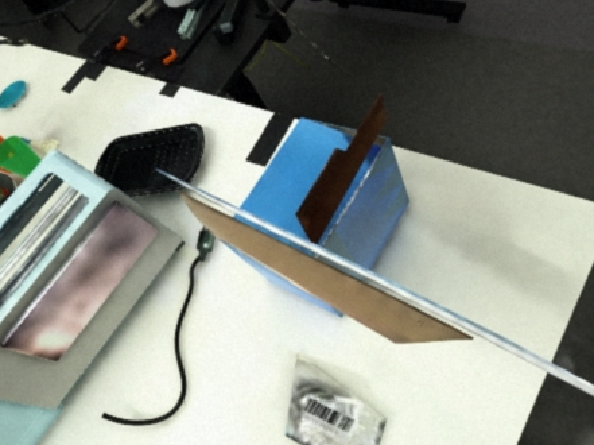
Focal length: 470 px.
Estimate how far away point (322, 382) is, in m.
0.603
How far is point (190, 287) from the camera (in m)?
0.748
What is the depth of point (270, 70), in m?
2.160
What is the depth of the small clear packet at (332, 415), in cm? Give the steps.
True size ≈ 12.5 cm
Endpoints: (291, 393), (379, 441)
Apparent size = √((379 - 291)² + (441 - 393)²) = 100 px
Distance from the camera = focal length × true size / apparent size = 470 × 12.5 / 100 = 58.8 cm
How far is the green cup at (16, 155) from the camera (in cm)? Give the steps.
True size ≈ 7.1 cm
Endpoints: (5, 169), (27, 144)
Apparent size = √((27 - 5)² + (169 - 144)²) = 33 px
Distance from the camera = focal length × true size / apparent size = 470 × 7.1 / 33 = 101.1 cm
